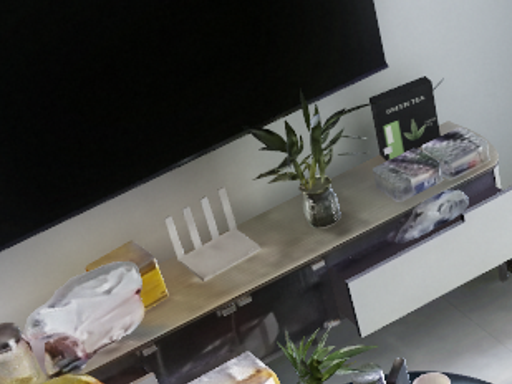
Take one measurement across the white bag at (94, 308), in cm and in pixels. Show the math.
Physical span ≈ 34.7 cm
Opposite edges: (33, 350), (140, 278)
Apparent span = √((140 - 33)² + (350 - 278)²) = 129 px
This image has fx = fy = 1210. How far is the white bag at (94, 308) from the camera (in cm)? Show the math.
Distance from the camera = focal length · physical span / apparent span = 1210 · 34.7 / 129 = 325.5 cm
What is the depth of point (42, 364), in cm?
328.9
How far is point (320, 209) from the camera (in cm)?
348.3
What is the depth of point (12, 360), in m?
3.20
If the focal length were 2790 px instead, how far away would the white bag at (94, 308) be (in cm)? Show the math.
Distance from the camera = focal length · physical span / apparent span = 2790 · 34.7 / 129 = 750.5 cm
